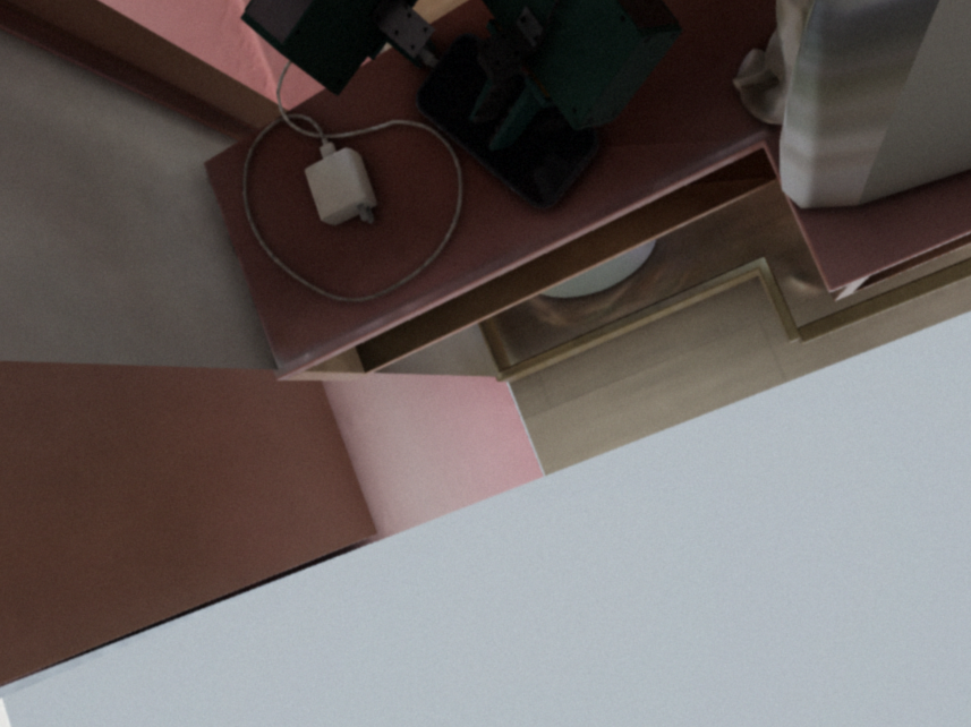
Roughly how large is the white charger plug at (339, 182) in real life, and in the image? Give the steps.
Real size ≈ 5.8 cm
Edges: (330, 155), (351, 217)
Apparent size = √((351 − 330)² + (217 − 155)²) = 65 px
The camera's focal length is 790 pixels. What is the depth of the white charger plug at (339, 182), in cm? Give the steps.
Distance from the camera = focal length × real size ÷ apparent size = 790 × 5.8 ÷ 65 = 70.5 cm
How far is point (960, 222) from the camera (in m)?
0.589
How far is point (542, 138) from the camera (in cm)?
67.3
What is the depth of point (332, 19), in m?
0.575
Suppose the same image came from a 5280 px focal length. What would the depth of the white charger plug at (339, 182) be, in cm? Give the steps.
Distance from the camera = focal length × real size ÷ apparent size = 5280 × 5.8 ÷ 65 = 471.1 cm
